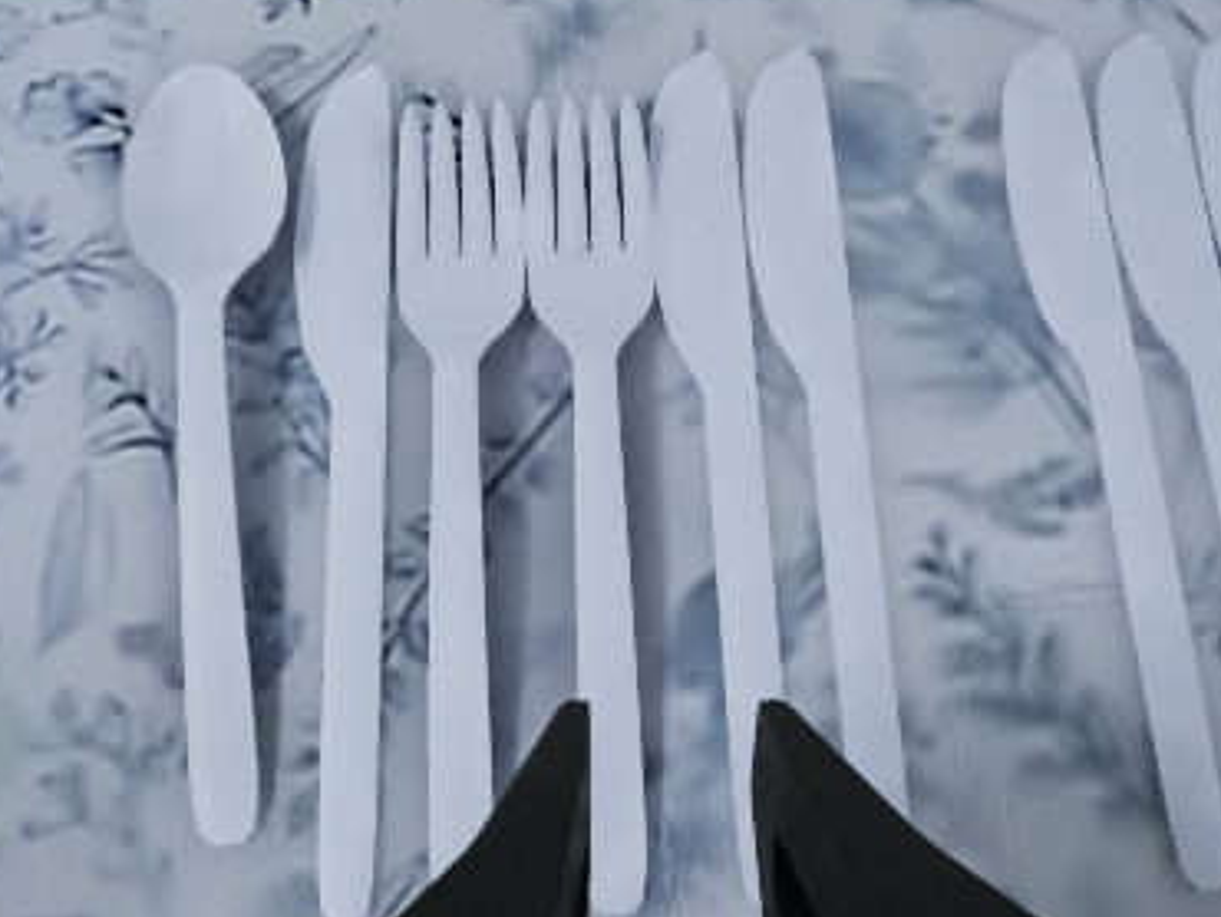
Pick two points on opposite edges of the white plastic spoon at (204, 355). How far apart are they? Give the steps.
True size ≈ 15.3 cm
Endpoints: (204, 62), (204, 837)
Size in the image = 837 − 62 = 775 px
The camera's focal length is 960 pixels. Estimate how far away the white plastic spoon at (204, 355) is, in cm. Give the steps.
Depth = focal length × true size / size in the image = 960 × 15.3 / 775 = 19.0 cm
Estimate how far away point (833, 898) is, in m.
0.075
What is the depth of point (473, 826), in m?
0.162
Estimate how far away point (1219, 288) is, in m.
0.189
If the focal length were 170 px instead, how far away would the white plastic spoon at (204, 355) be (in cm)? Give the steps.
Depth = focal length × true size / size in the image = 170 × 15.3 / 775 = 3.4 cm
